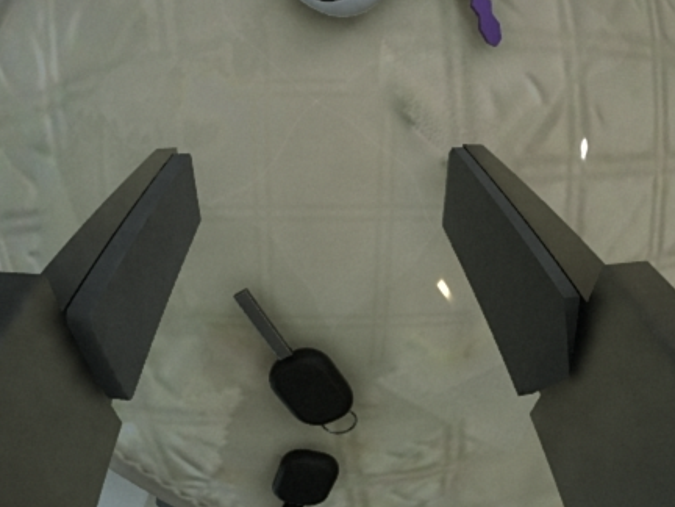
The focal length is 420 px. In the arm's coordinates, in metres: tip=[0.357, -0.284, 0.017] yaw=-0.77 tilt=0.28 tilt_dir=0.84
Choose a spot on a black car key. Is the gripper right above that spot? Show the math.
Black car key: pixel (319, 474)
Spot straight below the gripper: (320, 151)
Offset right in the image ≈ -0.003 m
Offset up in the image ≈ -0.135 m
Image right, in the arm's axes = (cos(yaw), sin(yaw)) = (cos(-0.77), sin(-0.77)) = (0.718, -0.696)
Image up, in the arm's axes = (-sin(yaw), cos(yaw)) = (0.696, 0.718)
Move = offset right · image right + offset up · image up = -0.003 · (0.718, -0.696) + (-0.135) · (0.696, 0.718) = (-0.096, -0.095) m
Goal = tip + move = (0.357, -0.284) + (-0.096, -0.095) = (0.261, -0.379) m
Distance to move = √((-0.096)² + (-0.095)²) = 0.135 m
Lined up (within 0.02 m)? 0.135 ≥ 0.02, so no
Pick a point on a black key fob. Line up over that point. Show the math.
Black key fob: pixel (311, 396)
Spot straight below the gripper: (320, 151)
Offset right in the image ≈ -0.005 m
Offset up in the image ≈ -0.088 m
Image right, in the arm's axes = (cos(yaw), sin(yaw)) = (cos(-0.77), sin(-0.77)) = (0.718, -0.696)
Image up, in the arm's axes = (-sin(yaw), cos(yaw)) = (0.696, 0.718)
Move = offset right · image right + offset up · image up = -0.005 · (0.718, -0.696) + (-0.088) · (0.696, 0.718) = (-0.065, -0.060) m
Goal = tip + move = (0.357, -0.284) + (-0.065, -0.060) = (0.292, -0.344) m
Distance to move = √((-0.065)² + (-0.060)²) = 0.088 m
Lined up before the move (within 0.02 m)? 0.088 ≥ 0.02, so no
